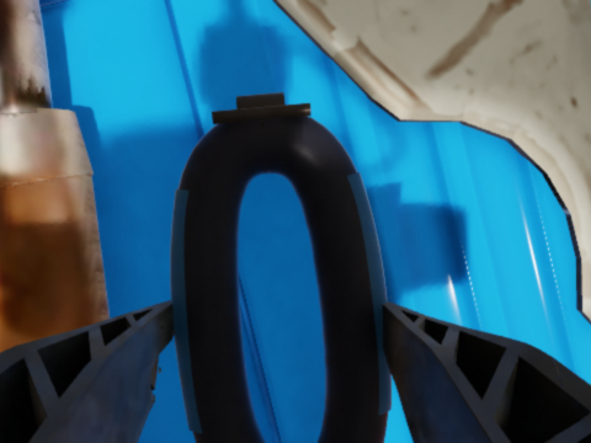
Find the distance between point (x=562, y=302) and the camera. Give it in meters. 0.190
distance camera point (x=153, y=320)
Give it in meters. 0.098
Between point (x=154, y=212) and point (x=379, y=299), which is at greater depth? point (x=154, y=212)
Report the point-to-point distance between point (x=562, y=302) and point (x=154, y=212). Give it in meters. 0.149
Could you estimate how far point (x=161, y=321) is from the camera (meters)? 0.104
